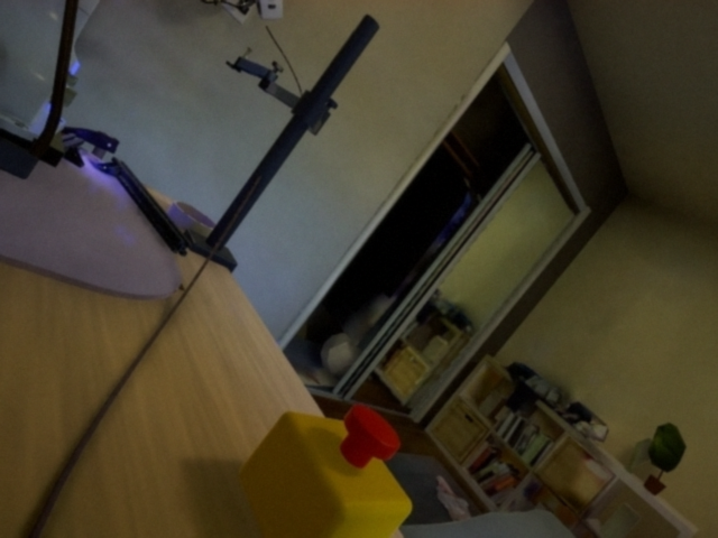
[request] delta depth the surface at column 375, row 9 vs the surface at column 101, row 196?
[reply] 1.03 m.
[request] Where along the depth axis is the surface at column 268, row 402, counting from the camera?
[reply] 0.40 m.
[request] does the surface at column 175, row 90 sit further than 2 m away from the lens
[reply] No.
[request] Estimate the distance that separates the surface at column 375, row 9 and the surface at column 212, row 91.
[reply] 0.68 m.
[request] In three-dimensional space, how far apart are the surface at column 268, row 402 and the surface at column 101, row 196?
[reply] 0.38 m.
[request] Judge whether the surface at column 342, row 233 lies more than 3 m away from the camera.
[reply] No.
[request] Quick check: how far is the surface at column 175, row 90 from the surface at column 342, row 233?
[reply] 0.93 m.
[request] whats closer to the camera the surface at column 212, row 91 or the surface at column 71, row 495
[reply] The surface at column 71, row 495.
